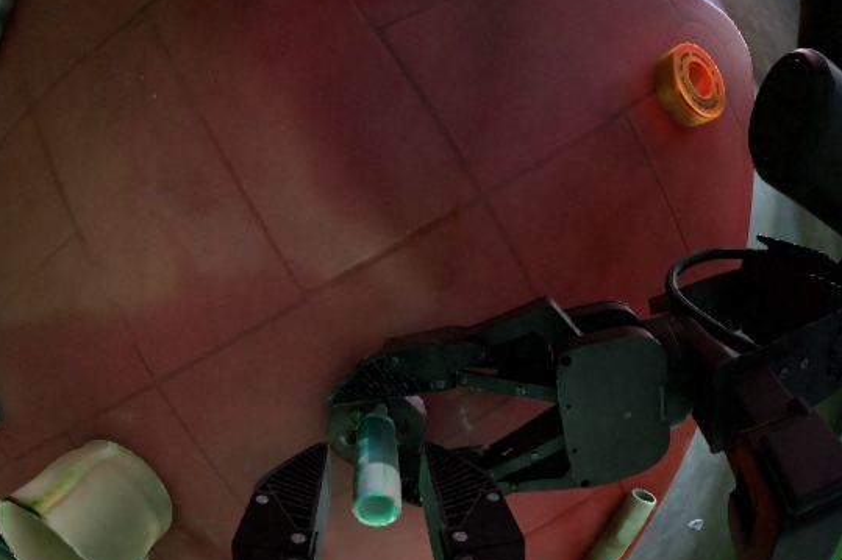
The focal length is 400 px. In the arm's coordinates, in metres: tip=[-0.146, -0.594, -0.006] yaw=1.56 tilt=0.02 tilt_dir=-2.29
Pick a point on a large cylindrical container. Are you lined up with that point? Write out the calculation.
Large cylindrical container: at (125, 507)
Spot straight below the gripper: (365, 408)
Offset right in the picture ≈ -0.156 m
Offset up in the picture ≈ -0.074 m
Picture right, in the arm's axes = (cos(yaw), sin(yaw)) = (cos(1.56), sin(1.56)) = (0.011, 1.000)
Picture up, in the arm's axes = (-sin(yaw), cos(yaw)) = (-1.000, 0.011)
Move = offset right × picture right + offset up × picture up = -0.156 × (0.011, 1.000) + (-0.074) × (-1.000, 0.011) = (0.072, -0.157) m
Target = tip + move = (-0.146, -0.594) + (0.072, -0.157) = (-0.074, -0.751) m
Length of the move = √(0.072² + (-0.157)²) = 0.173 m
Lined up (within 0.02 m)? 0.173 ≥ 0.02, so no
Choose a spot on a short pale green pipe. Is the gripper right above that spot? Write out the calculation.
Short pale green pipe: at (631, 510)
Spot straight below the gripper: (365, 408)
Offset right in the picture ≈ 0.203 m
Offset up in the picture ≈ -0.107 m
Picture right, in the arm's axes = (cos(yaw), sin(yaw)) = (cos(1.56), sin(1.56)) = (0.011, 1.000)
Picture up, in the arm's axes = (-sin(yaw), cos(yaw)) = (-1.000, 0.011)
Move = offset right × picture right + offset up × picture up = 0.203 × (0.011, 1.000) + (-0.107) × (-1.000, 0.011) = (0.109, 0.202) m
Target = tip + move = (-0.146, -0.594) + (0.109, 0.202) = (-0.037, -0.392) m
Length of the move = √(0.109² + 0.202²) = 0.230 m
Lined up (within 0.02 m)? 0.230 ≥ 0.02, so no
